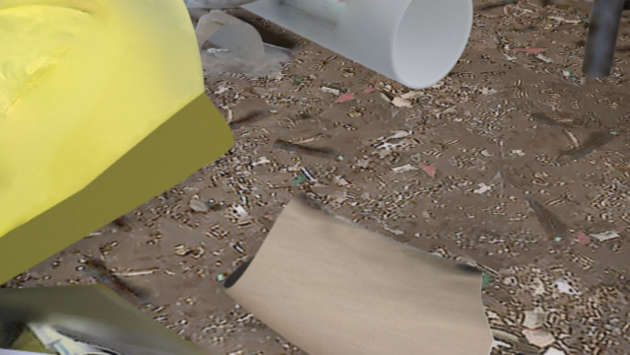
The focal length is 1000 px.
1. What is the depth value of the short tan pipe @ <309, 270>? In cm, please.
62 centimeters
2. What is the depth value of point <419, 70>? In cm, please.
104 centimeters
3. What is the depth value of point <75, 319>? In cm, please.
66 centimeters
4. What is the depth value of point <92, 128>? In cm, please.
67 centimeters
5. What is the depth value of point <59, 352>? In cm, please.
63 centimeters
